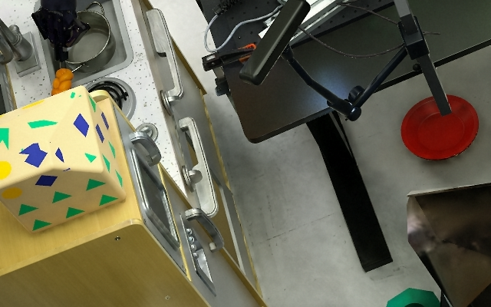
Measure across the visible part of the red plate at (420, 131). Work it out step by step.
True size: about 17.5 cm
Opposite edges: (401, 131), (478, 123)
Size in pixels = sqrt((478 - 401)^2 + (131 - 123)^2) = 77 px
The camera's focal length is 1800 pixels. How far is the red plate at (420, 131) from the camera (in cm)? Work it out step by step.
Distance from the camera = focal length * true size / size in pixels = 1800 * 17.5 / 77 = 409.1 cm
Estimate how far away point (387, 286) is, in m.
3.949
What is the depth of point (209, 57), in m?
3.445
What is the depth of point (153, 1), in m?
4.501
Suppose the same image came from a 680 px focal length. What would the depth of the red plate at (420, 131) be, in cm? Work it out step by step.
Distance from the camera = focal length * true size / size in pixels = 680 * 17.5 / 77 = 154.5 cm
